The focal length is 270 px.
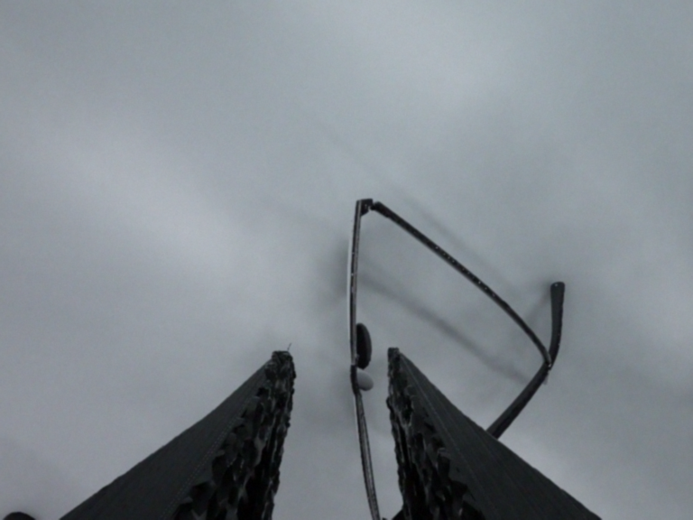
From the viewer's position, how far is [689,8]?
5.41 inches

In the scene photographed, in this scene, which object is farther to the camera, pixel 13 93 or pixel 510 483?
pixel 13 93

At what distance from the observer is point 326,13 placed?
13.3 cm

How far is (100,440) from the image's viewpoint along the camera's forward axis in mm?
166

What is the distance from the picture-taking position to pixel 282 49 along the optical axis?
5.33 inches

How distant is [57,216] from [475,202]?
226mm

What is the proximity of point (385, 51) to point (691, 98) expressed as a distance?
0.165 metres

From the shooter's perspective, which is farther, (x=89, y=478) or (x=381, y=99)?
(x=89, y=478)

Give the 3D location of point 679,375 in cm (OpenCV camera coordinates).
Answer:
(20.8, 7.2, 17.0)

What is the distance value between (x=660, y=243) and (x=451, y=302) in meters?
0.124

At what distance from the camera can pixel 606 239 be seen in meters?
0.155

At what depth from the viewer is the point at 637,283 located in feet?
0.523

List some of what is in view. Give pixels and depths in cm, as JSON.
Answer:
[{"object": "black sunglasses", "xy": [360, 348], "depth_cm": 12.5}]

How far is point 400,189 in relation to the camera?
147mm

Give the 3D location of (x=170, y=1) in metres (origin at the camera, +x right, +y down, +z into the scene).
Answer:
(-0.085, -0.125, 0.131)

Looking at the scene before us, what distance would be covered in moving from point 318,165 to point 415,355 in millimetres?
122

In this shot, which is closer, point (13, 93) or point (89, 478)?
point (13, 93)

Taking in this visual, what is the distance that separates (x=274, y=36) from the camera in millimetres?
134
